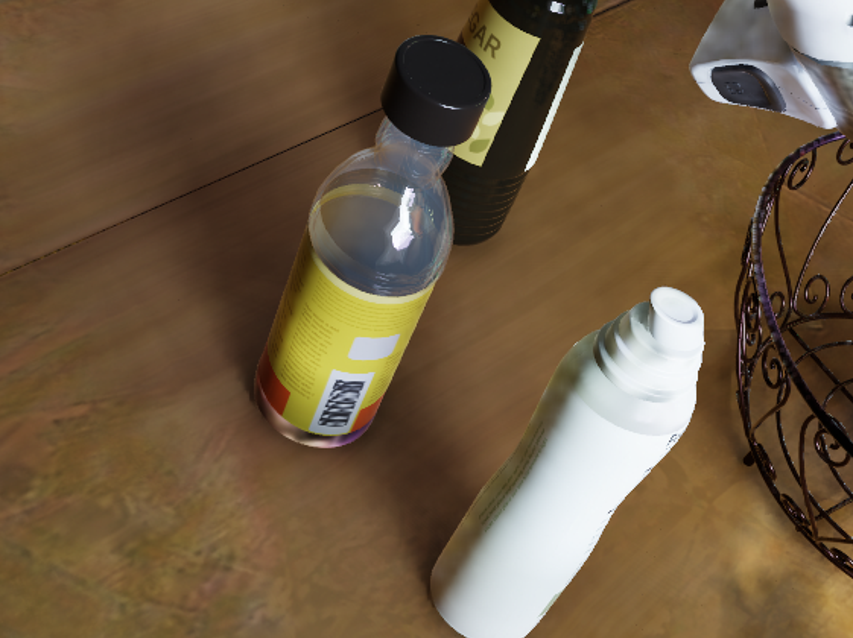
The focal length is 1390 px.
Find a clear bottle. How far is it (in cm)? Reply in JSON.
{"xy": [379, 292], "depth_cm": 57.2}
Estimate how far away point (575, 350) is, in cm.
51.0
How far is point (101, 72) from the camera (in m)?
0.765
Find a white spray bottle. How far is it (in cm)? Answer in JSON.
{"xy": [584, 444], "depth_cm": 50.8}
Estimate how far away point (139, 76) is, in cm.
77.2
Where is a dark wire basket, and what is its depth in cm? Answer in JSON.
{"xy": [770, 195], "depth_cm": 71.1}
